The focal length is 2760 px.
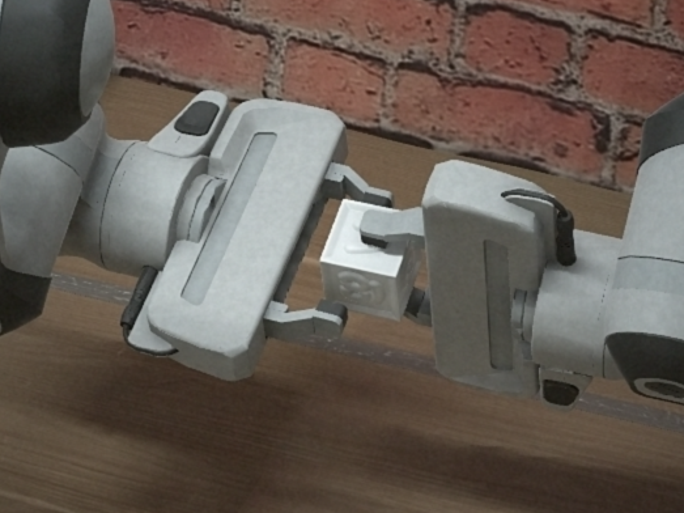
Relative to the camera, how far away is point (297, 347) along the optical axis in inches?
79.40

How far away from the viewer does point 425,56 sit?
7.213 ft

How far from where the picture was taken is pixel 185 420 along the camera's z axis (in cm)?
194.3

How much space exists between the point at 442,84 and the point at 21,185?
0.60 m

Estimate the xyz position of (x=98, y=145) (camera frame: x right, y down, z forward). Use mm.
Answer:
(-156, -71, 1769)

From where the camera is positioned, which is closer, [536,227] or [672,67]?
[536,227]

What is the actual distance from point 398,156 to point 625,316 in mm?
652

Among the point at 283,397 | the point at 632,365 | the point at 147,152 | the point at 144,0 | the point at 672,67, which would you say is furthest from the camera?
the point at 144,0

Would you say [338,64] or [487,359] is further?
[338,64]

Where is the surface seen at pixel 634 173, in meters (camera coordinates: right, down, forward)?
(0.232, -0.066, 2.183)

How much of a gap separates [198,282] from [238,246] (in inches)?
1.40

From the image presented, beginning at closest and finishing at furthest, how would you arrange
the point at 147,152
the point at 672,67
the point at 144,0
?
the point at 147,152
the point at 672,67
the point at 144,0

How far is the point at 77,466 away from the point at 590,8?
21.66 inches

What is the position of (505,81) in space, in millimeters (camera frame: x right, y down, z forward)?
(130, -138, 2186)

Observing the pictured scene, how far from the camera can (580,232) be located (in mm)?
1724

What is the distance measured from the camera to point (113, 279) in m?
2.08

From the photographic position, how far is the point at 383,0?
2.19m

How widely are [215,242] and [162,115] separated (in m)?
0.52

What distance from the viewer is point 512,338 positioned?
69.39 inches

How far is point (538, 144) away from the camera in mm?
2205

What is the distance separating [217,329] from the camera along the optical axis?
1.72 metres

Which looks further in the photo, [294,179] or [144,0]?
[144,0]

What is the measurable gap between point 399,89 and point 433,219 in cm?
55.7
